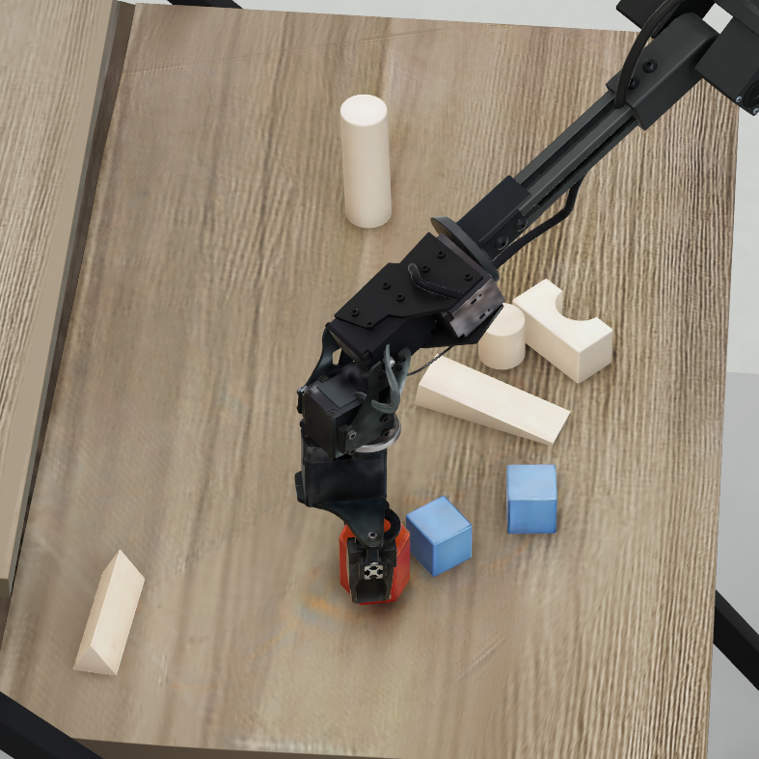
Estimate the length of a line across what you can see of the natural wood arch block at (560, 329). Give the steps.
True size ~ 6.9 cm
Opposite edges: (518, 296), (606, 365)
Apparent size = sqrt((606 - 518)**2 + (365 - 296)**2) = 112 px
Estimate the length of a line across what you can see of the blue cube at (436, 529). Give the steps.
True size ~ 4.0 cm
Opposite edges: (424, 505), (454, 565)
Apparent size = sqrt((454 - 424)**2 + (565 - 505)**2) = 67 px
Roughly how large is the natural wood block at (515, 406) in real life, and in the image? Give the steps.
True size ~ 9.1 cm
Opposite edges: (422, 378), (566, 422)
Apparent size = sqrt((566 - 422)**2 + (422 - 378)**2) = 151 px
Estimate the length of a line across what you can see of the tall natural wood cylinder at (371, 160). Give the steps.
True size ~ 2.9 cm
Opposite edges: (343, 162), (389, 160)
Apparent size = sqrt((389 - 343)**2 + (162 - 160)**2) = 46 px
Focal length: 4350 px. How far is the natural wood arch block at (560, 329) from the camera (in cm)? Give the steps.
Distance = focal length * true size / apparent size = 4350 * 6.9 / 112 = 268.0 cm
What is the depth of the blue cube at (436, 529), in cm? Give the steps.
Distance = focal length * true size / apparent size = 4350 * 4.0 / 67 = 259.7 cm
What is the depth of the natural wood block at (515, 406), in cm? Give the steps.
Distance = focal length * true size / apparent size = 4350 * 9.1 / 151 = 262.2 cm
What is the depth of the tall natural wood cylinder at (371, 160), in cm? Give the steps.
Distance = focal length * true size / apparent size = 4350 * 2.9 / 46 = 274.2 cm
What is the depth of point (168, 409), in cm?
264.3
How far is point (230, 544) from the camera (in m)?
2.565
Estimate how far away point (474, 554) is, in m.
2.563
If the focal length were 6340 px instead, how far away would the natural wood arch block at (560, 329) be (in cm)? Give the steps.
Distance = focal length * true size / apparent size = 6340 * 6.9 / 112 = 390.6 cm
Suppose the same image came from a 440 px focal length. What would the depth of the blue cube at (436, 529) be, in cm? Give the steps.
Distance = focal length * true size / apparent size = 440 * 4.0 / 67 = 26.3 cm
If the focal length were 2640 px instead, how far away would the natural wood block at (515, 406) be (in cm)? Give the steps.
Distance = focal length * true size / apparent size = 2640 * 9.1 / 151 = 159.1 cm
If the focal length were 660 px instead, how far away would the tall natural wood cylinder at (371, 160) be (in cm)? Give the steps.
Distance = focal length * true size / apparent size = 660 * 2.9 / 46 = 41.6 cm
